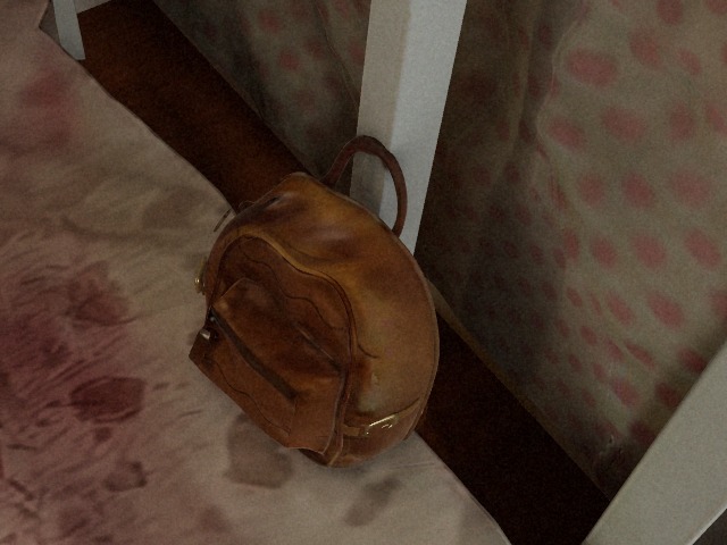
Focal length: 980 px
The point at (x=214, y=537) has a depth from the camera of 0.785m.
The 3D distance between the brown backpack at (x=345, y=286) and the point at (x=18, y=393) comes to 0.327m.
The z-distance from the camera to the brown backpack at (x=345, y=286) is 0.708m.
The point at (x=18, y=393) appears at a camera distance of 0.843m.
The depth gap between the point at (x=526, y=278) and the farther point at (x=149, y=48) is 0.678m.
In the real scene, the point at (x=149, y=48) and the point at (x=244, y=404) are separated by 0.890m, point to point.
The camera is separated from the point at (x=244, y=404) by 0.799m.
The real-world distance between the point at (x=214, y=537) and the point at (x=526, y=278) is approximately 0.338m.
